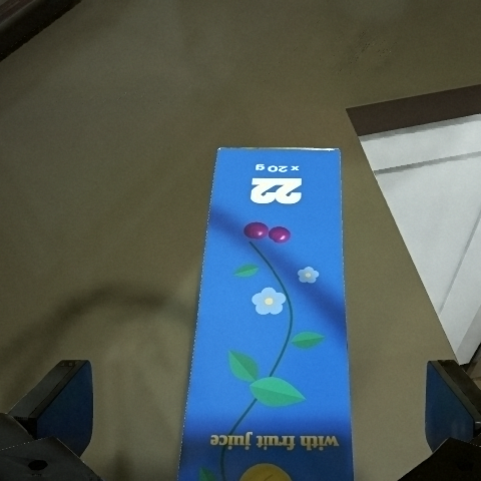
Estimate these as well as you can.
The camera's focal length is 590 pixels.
How far vertically does the surface at [142, 119] sit from the gripper's forward line, in the gripper's own frame? 102 mm up
Is the surface at [373, 310] sitting left or right of the fingertips? Right
What vertical jog, in the gripper frame, puts the fingertips in line with the surface at [195, 87]? 134 mm up
How far laterally do the gripper fingers have to travel to be aligned with the blue box at [247, 378]? 5 mm to the left
Measured only along the gripper's pointing direction, how far away from the fingertips is the blue box at [247, 378]? 39 mm
Estimate how much forward motion is left before the fingertips come level with the surface at [195, 87]. 412 mm
Determine the axial distance between the fingertips and the surface at [142, 119]. 384 mm
